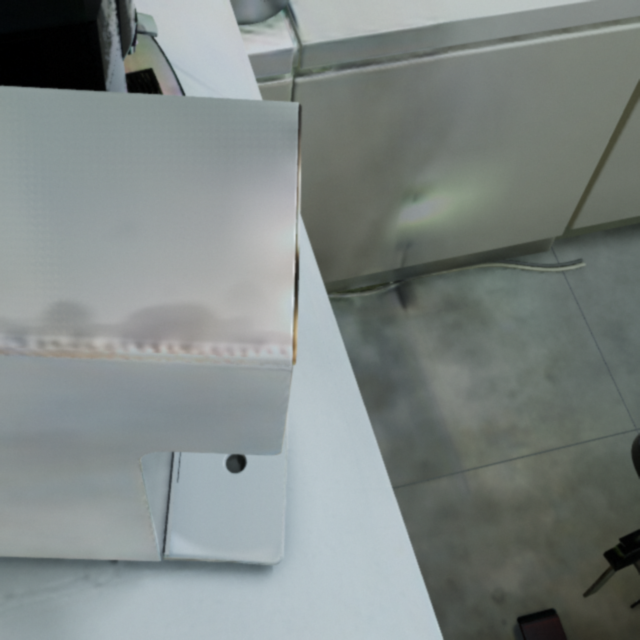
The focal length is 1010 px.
distance camera the tray near [170, 487]
[a] 33.6 inches [b] 16.7 inches [c] 136.8 inches [d] 67.8 inches
Answer: a
How do the point at [135, 532] and the point at [473, 403] compare, which is closer to the camera?
[a] the point at [473, 403] [b] the point at [135, 532]
Answer: b
Taking depth into account, what's the distance between the point at [179, 260] and the tray near [170, 487]?
[a] 7.9 inches [b] 14.2 inches [c] 25.5 inches
Answer: b
What's the z-distance of the point at [179, 260] from the camera?
[a] 208.2 inches [b] 21.4 inches [c] 97.5 inches [d] 45.6 inches
Answer: b
which one closer to camera, the point at [606, 502] or the point at [166, 433]?
[a] the point at [166, 433] [b] the point at [606, 502]
Answer: a
I want to know how far the point at [127, 527] is from the camera.
[a] 29.7 inches [b] 18.0 inches [c] 48.9 inches [d] 80.5 inches
Answer: a
